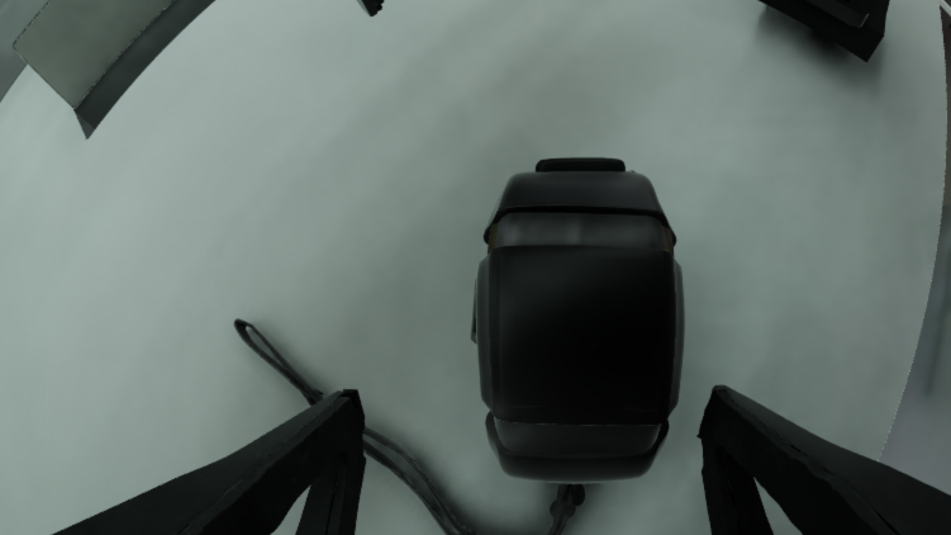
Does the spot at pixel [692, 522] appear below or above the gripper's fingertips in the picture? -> The spot at pixel [692, 522] appears below the gripper's fingertips in the picture.
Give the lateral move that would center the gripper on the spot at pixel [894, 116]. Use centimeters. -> 22.5 centimetres to the right, more or less.
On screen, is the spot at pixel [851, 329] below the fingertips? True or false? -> False.
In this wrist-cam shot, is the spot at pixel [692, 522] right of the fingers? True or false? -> True
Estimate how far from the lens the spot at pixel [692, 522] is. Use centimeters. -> I'd estimate 14.3 centimetres.
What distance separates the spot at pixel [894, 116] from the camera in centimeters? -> That's 20.4 centimetres.
